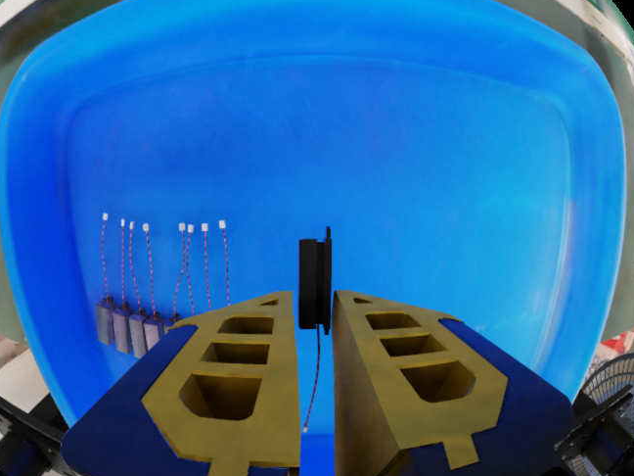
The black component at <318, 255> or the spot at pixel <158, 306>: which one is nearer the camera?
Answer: black component at <318, 255>
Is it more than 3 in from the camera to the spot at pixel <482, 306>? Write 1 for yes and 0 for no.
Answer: 1
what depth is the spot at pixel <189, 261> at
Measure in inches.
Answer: 4.9
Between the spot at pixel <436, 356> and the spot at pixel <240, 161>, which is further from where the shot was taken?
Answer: spot at pixel <240, 161>
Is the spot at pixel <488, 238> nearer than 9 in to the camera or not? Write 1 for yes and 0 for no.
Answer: 1
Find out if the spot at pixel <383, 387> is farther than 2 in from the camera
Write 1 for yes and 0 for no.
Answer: 0
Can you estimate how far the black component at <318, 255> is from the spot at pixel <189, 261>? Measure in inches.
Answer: 3.0
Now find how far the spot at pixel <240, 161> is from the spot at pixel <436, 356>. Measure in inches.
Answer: 4.3
